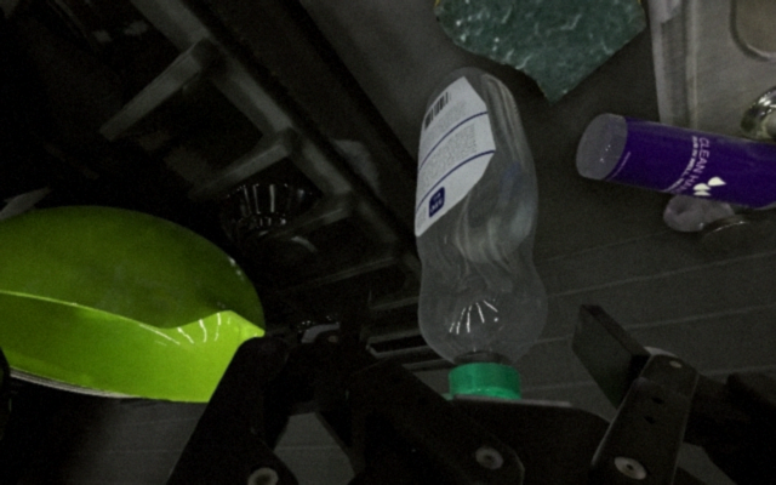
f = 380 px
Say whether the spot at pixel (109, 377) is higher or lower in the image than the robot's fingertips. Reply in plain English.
In the image, the spot at pixel (109, 377) appears lower than the robot's fingertips.
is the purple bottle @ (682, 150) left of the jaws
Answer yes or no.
no
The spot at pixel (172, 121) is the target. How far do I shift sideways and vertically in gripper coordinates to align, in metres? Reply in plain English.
The alignment correction needed for the spot at pixel (172, 121) in the gripper frame is 0.207 metres left and 0.081 metres up.
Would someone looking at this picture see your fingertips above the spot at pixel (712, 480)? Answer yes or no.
Yes.
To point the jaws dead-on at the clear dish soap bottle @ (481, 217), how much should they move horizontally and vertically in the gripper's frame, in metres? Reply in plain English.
Pointing the fingers straight at the clear dish soap bottle @ (481, 217) calls for a shift of 0.009 metres right and 0.035 metres up.
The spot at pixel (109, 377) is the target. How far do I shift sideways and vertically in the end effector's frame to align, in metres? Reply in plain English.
To line the gripper up with the spot at pixel (109, 377) in its own frame, it should move 0.265 metres left and 0.116 metres down.
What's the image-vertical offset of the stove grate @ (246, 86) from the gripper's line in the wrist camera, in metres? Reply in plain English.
The up/down offset of the stove grate @ (246, 86) from the tool axis, in the gripper's frame, is 0.097 metres up.
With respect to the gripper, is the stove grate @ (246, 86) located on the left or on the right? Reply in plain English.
To bring the tool in line with the stove grate @ (246, 86), nudge it left.
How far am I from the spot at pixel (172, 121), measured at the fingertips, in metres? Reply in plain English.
Measured from the fingertips, the spot at pixel (172, 121) is 0.262 metres away.
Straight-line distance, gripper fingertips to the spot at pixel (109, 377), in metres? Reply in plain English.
Distance from the fingertips to the spot at pixel (109, 377): 0.303 metres.
